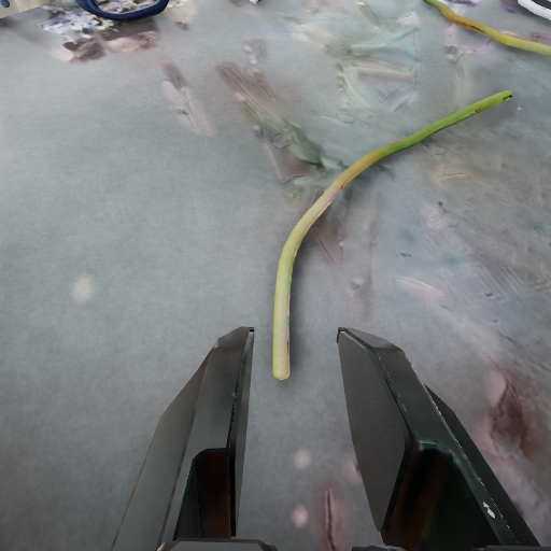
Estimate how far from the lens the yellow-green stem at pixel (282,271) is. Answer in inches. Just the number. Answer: 6.2
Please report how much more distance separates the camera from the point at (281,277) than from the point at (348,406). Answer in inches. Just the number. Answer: 2.6
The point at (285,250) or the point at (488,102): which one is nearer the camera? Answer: point at (285,250)
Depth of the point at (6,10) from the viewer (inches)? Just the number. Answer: 10.1
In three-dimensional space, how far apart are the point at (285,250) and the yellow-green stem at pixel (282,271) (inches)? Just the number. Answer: 0.5
